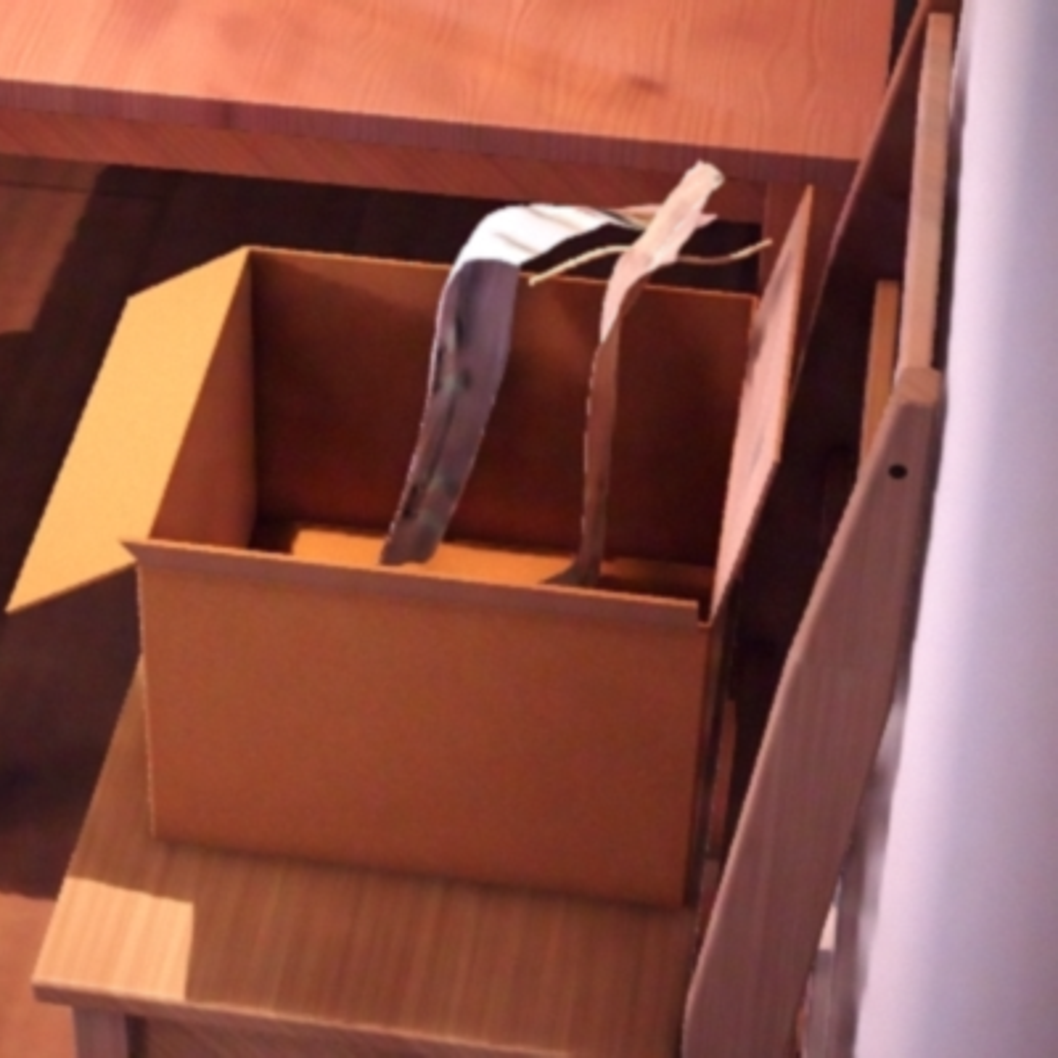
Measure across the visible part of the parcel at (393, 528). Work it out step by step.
True span ≈ 38.2 cm
Opposite edges: (349, 864), (428, 264)
Span in pixels = √((428 − 349)² + (864 − 264)²) = 605 px
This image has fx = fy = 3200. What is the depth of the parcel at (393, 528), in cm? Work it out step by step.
Distance from the camera = focal length × true span / span in pixels = 3200 × 38.2 / 605 = 202.0 cm
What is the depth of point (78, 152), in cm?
211.5
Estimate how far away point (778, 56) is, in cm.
201.4
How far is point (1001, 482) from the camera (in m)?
1.025
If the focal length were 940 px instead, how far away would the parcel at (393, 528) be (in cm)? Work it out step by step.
Distance from the camera = focal length × true span / span in pixels = 940 × 38.2 / 605 = 59.4 cm
